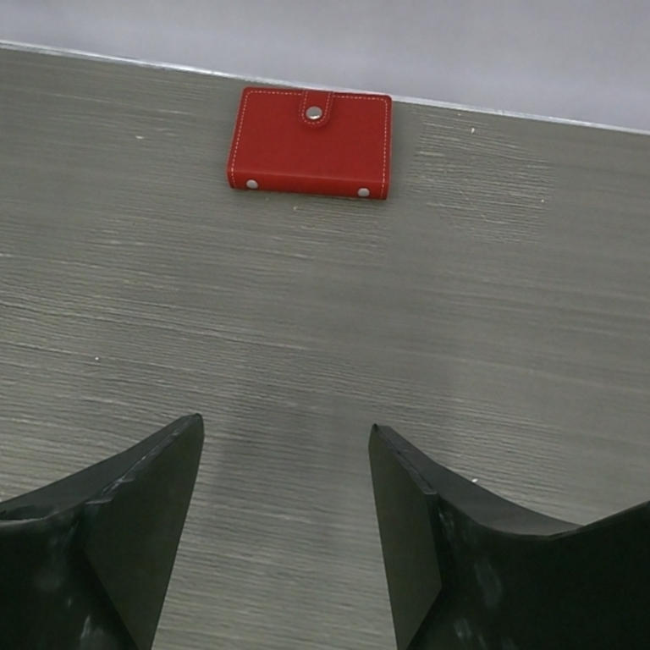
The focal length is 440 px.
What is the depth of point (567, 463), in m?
0.236
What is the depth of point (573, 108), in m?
0.358
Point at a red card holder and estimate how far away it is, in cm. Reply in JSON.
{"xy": [283, 138], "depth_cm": 29.5}
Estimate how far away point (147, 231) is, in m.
0.290
